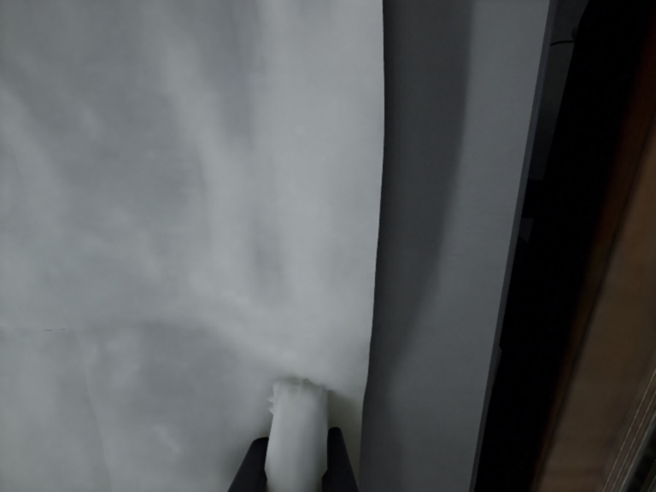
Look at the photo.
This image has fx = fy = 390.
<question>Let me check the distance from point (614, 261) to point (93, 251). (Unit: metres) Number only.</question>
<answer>0.207</answer>
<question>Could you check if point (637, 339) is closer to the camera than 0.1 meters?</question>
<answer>no</answer>
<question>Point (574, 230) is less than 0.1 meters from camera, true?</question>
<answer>no</answer>
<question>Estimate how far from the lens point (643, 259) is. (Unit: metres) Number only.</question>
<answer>0.177</answer>
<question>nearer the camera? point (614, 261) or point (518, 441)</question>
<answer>point (614, 261)</answer>
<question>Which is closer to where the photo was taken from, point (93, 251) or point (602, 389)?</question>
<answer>point (93, 251)</answer>
